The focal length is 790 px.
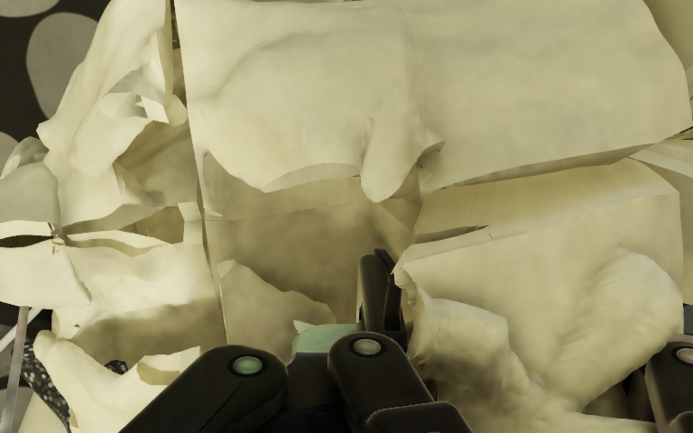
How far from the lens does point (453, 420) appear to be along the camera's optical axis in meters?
0.10

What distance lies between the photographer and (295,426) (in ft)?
0.38

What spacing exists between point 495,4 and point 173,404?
0.11m

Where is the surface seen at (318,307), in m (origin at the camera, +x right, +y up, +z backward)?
(-0.006, -0.020, -0.171)

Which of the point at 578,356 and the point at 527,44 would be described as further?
the point at 527,44

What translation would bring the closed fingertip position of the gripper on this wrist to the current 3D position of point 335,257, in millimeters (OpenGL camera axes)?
(-30, 8, -15)

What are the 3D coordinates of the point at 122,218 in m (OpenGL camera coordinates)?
(-0.051, -0.001, -0.179)

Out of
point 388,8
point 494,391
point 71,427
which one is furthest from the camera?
point 71,427

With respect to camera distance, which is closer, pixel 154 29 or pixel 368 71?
pixel 368 71

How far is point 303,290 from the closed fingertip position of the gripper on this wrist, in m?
0.04

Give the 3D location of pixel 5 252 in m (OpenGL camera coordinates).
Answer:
(-0.076, -0.008, -0.177)

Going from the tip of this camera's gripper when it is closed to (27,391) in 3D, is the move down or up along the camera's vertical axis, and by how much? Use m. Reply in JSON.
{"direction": "down", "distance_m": 0.129}

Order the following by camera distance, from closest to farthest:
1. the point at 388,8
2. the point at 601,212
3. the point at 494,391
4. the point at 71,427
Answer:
the point at 494,391
the point at 601,212
the point at 388,8
the point at 71,427

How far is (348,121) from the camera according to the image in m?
0.13

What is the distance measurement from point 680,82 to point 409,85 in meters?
0.06

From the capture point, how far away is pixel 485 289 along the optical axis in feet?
0.43

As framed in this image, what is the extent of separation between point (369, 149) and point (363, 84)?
0.01 m

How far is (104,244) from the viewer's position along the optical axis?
0.18 metres

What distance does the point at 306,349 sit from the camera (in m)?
0.13

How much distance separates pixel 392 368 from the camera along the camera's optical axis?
0.383 feet

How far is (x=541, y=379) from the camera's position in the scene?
127 millimetres

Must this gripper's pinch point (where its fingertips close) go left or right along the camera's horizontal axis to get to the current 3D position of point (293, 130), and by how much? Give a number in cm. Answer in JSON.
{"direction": "left", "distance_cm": 3.6}

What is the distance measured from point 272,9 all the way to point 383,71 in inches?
1.30

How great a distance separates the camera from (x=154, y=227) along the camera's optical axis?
226mm

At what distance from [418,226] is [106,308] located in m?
0.09

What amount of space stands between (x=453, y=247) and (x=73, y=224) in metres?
0.10

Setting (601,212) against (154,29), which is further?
(154,29)
